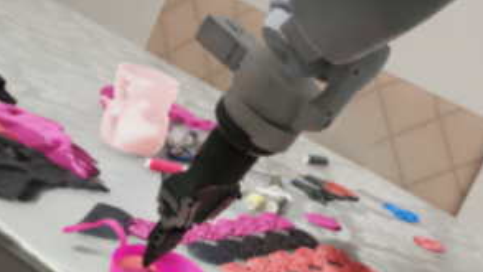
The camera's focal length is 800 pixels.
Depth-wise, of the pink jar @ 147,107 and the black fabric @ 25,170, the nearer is the black fabric.
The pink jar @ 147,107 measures 86 mm across.
